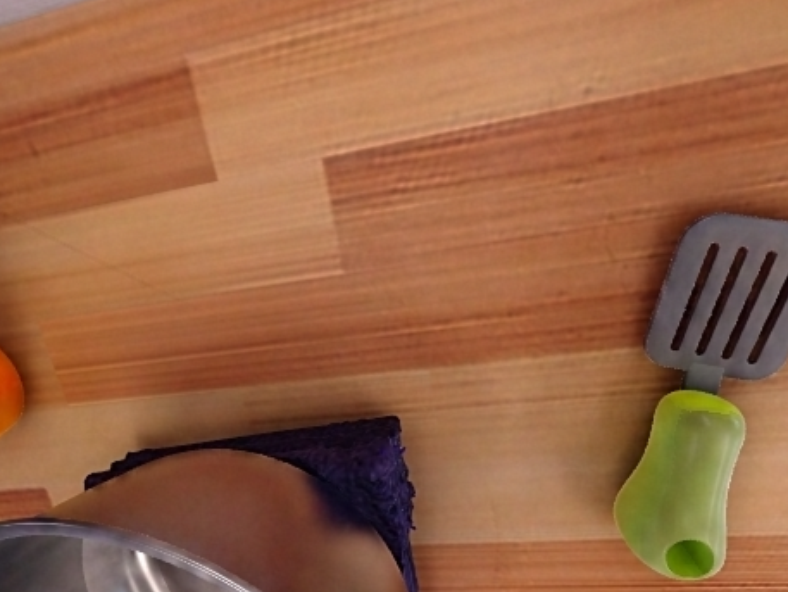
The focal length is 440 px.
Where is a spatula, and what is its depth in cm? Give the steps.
Location: (650, 515)
Endpoints: (641, 559), (770, 219)
Span in the image = √((770 - 641)² + (559 - 219)²) = 364 px
Real span ≈ 8.5 cm
Depth = focal length · real span / span in the image = 440 · 8.5 / 364 = 10.3 cm
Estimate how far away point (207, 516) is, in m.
0.083
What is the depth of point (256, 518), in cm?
8.7
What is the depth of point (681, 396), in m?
0.108
